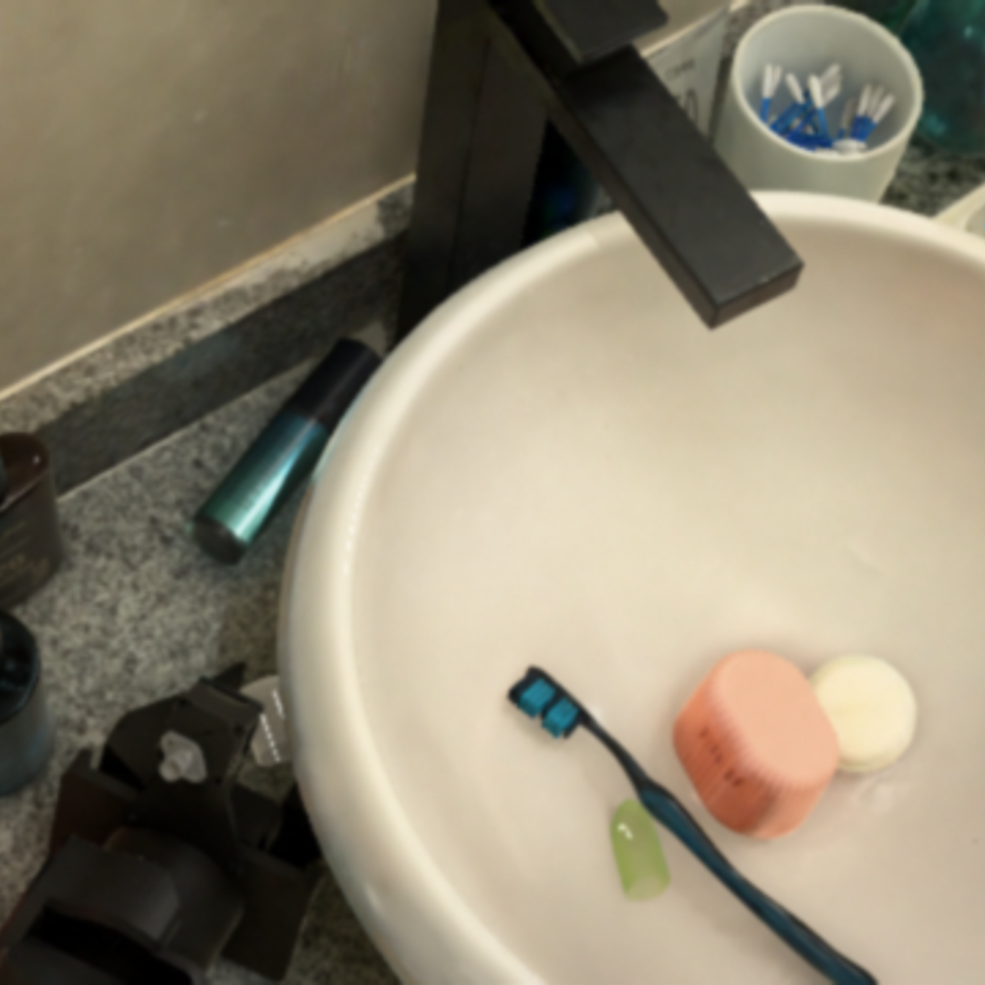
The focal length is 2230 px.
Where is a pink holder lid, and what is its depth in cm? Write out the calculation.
Location: (764, 783)
Edge pixels: (713, 667), (801, 824)
Apparent size = √((801 - 713)² + (824 - 667)²) = 180 px
Real size ≈ 6.9 cm
Depth = focal length × real size / apparent size = 2230 × 6.9 / 180 = 85.5 cm
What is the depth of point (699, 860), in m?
0.843
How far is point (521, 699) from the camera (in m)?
0.860
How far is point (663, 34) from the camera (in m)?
0.989
